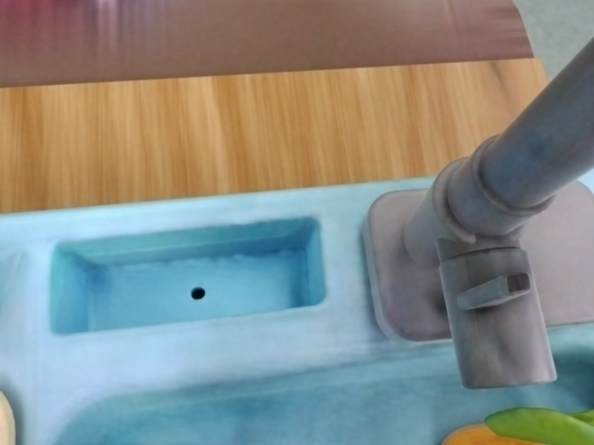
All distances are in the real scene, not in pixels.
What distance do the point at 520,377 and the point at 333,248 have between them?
80 mm

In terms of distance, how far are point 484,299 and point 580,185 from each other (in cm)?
9.8

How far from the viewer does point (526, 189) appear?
11.7cm

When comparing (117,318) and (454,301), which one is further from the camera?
(117,318)

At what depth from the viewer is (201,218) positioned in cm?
19.2

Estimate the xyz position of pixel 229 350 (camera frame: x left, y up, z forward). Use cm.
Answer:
(2.3, -4.3, 17.8)

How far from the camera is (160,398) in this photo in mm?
187

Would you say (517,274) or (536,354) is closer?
(517,274)

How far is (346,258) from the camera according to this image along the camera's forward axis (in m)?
0.19

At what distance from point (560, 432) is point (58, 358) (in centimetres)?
16.5

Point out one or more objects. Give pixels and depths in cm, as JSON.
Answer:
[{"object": "gray toy faucet spout", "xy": [542, 144], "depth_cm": 10.3}, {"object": "gray toy faucet knob", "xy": [508, 316], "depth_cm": 13.5}]

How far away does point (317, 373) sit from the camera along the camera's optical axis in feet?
0.61

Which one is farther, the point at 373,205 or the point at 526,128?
the point at 373,205

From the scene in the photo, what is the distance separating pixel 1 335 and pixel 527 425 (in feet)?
0.58

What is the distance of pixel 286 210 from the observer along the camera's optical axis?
195mm

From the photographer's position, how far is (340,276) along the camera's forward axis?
0.19 meters

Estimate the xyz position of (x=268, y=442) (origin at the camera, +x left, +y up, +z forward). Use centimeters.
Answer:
(1.2, -9.2, 22.1)

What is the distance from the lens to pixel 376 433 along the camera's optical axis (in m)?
0.23
